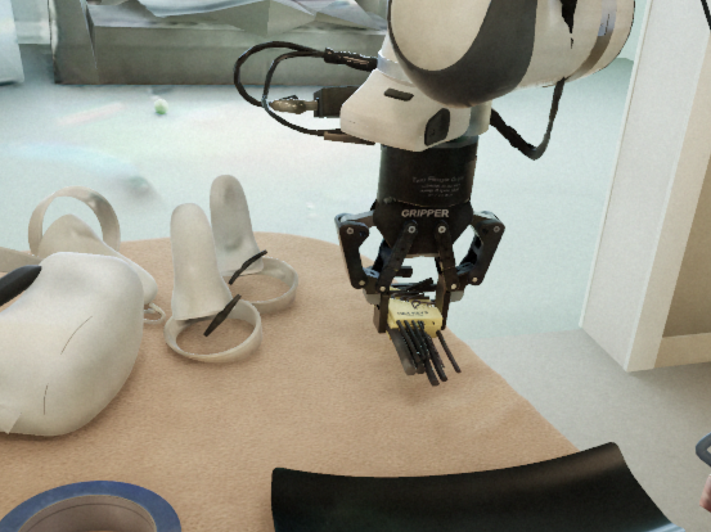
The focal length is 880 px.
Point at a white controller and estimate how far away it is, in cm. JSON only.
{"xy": [197, 289], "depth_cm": 72.8}
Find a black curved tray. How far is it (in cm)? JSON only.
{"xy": [610, 509], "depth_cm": 61.0}
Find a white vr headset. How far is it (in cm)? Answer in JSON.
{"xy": [31, 372], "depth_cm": 59.7}
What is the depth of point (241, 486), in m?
0.62
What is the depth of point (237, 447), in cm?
65.5
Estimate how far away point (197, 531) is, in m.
0.57
